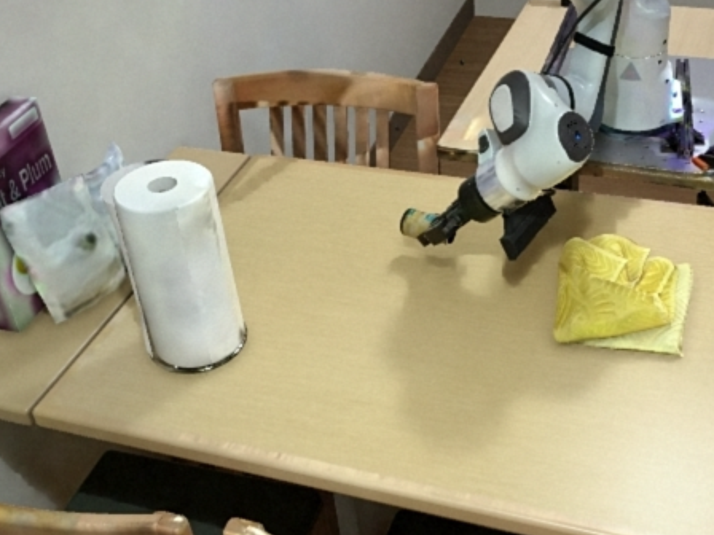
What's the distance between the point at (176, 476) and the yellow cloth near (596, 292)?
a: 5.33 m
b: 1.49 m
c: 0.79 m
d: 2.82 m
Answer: c
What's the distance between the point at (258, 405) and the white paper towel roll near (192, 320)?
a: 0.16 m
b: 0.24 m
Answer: a
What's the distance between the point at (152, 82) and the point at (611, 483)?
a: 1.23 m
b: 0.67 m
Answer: a
